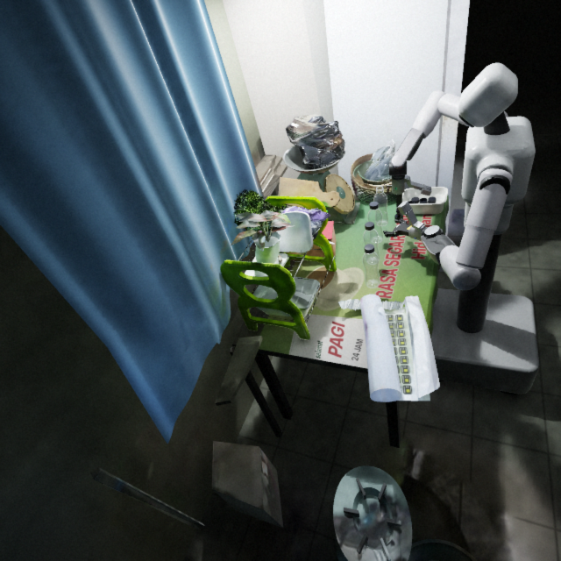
i need the depth for the black plastic bag @ <314, 131>
Give it in meters.
Answer: 1.78 m
Checking: how far is the green dish rack @ <229, 272> from my camera right now, in meters?
Answer: 1.37 m
What's the camera's distance to the white sheet @ <398, 330>, in meters?
Answer: 1.44 m
What is the depth value of the white pot @ <271, 243>, in meters?
Answer: 1.35 m
